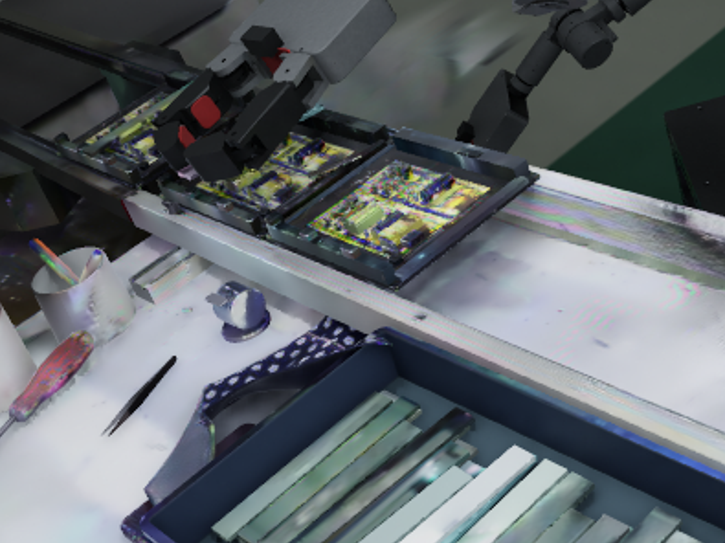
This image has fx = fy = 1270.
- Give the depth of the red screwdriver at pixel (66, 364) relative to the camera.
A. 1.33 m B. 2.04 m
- A
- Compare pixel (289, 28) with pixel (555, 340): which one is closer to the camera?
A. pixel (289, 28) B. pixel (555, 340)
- B
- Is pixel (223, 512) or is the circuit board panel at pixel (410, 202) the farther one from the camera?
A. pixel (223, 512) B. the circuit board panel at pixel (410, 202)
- B
